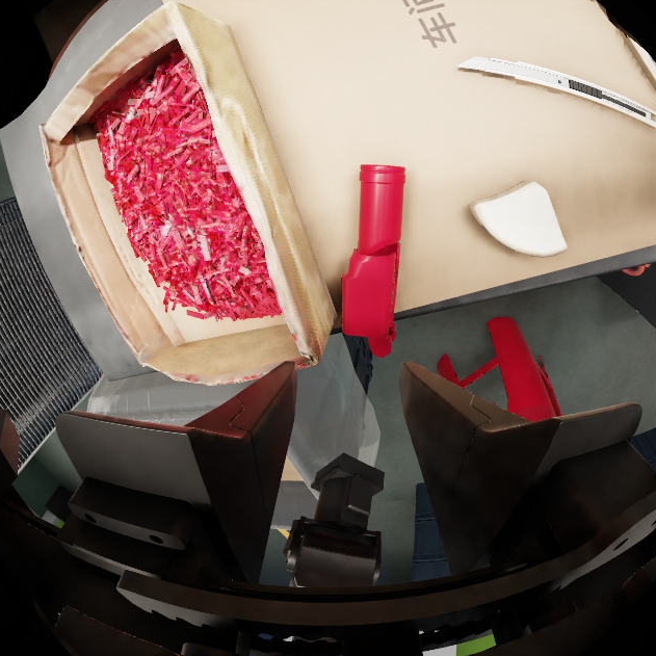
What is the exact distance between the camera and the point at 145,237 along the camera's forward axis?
218mm

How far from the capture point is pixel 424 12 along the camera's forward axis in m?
0.110

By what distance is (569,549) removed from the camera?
0.095ft

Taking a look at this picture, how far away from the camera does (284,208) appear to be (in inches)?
6.68

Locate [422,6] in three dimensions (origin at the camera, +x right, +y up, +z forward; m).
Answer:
(0.057, 0.193, 0.107)

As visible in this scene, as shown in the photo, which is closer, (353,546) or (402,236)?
(402,236)

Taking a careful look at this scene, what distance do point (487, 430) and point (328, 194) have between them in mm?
171

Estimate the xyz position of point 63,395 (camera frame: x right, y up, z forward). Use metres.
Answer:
(-0.682, -0.174, 0.582)

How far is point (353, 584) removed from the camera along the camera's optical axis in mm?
189

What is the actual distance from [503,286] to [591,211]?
0.089m

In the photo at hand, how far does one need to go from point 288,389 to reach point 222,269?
15.3 cm

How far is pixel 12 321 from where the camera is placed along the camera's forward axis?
1.561ft

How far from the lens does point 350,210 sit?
188mm

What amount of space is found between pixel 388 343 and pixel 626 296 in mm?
563

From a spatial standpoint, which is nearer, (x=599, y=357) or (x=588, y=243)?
(x=588, y=243)

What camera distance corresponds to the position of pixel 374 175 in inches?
5.94
